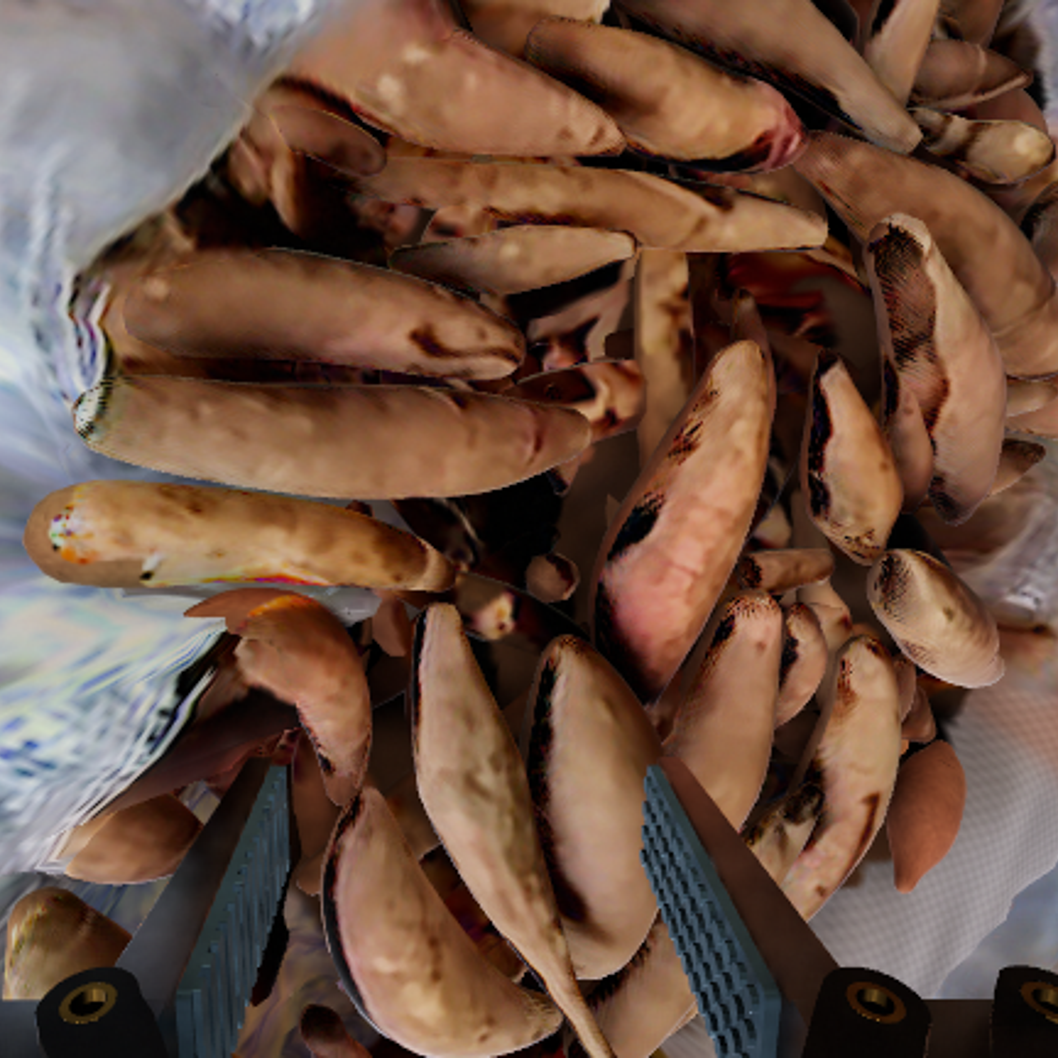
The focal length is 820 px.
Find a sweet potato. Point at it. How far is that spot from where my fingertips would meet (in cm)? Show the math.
Where the fingertips would meet: at (463, 796), depth ≈ 16.9 cm
Sweet potato: at (483, 794), depth ≈ 18.4 cm
Ahead = object depth - fingertip depth = 18.4 - 16.9 = 1.5 cm
Right of the fingertips ≈ 0.5 cm
Down from the fingertips ≈ 0.4 cm
Total distance = √(ahead² + right² + down²) = √(1.5² + 0.5² + 0.4²) = 1.6 cm
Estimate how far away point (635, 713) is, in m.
0.198
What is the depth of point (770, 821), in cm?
24.9
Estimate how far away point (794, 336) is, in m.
0.254
